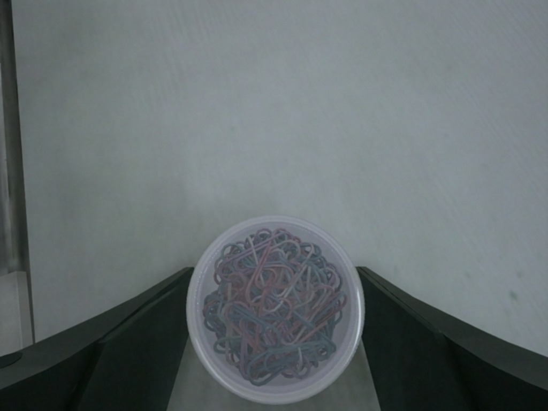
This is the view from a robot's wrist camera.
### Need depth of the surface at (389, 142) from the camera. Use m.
That's 0.152 m.

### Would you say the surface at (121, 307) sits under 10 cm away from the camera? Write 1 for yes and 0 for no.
1

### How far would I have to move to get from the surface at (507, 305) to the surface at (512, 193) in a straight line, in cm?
Estimated: 5.9 cm.

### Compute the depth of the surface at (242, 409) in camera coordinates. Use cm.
Maybe 11.3 cm.

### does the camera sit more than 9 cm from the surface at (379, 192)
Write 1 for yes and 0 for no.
1

